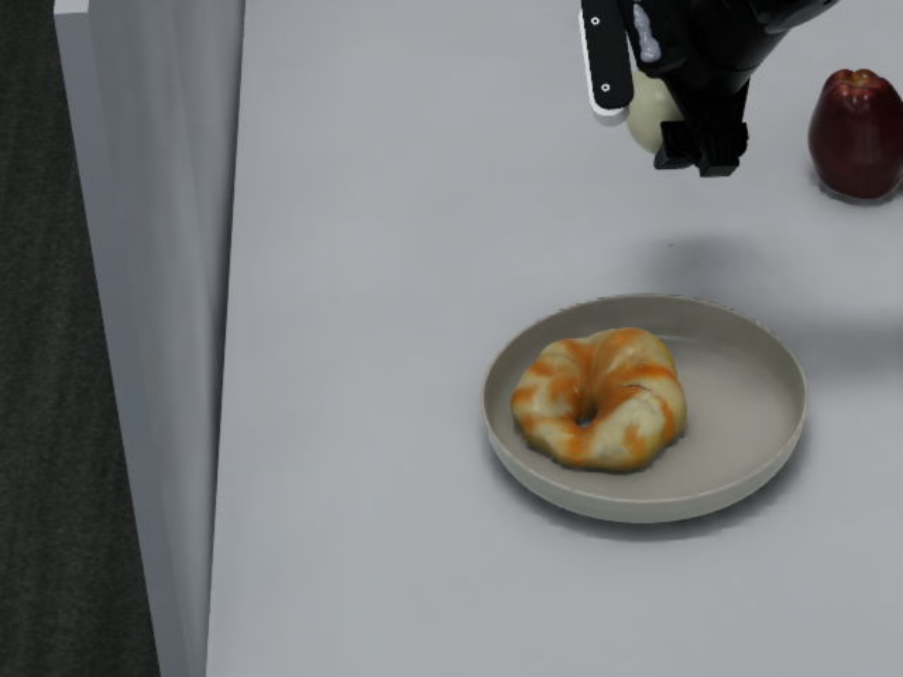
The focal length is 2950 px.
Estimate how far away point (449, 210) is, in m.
2.09
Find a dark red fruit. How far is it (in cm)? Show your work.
Position in the image: (844, 138)
Edge pixels: (855, 72), (855, 198)
Size in pixels = 198 - 72 = 126 px
Actual size ≈ 8.9 cm
Depth = focal length × actual size / size in pixels = 2950 × 8.9 / 126 = 208.4 cm
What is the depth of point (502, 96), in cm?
220.6
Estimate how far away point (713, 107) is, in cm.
183.2
